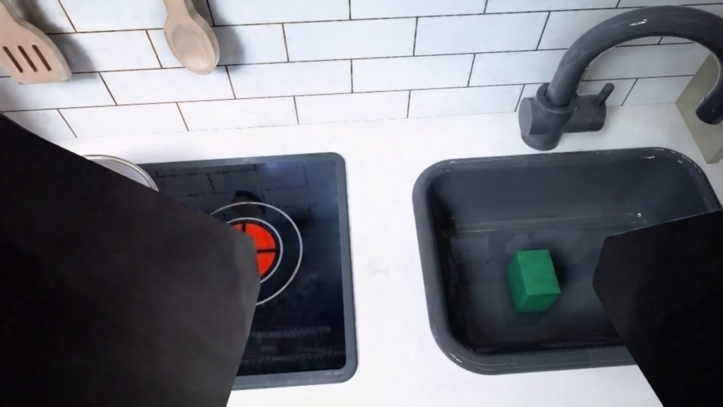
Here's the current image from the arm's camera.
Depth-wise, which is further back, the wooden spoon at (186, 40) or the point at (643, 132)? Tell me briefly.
The point at (643, 132) is the farther one.
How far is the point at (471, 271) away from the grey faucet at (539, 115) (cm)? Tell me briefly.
That's roughly 14.3 centimeters.
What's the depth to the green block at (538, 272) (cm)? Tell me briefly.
Its depth is about 42.6 centimeters.
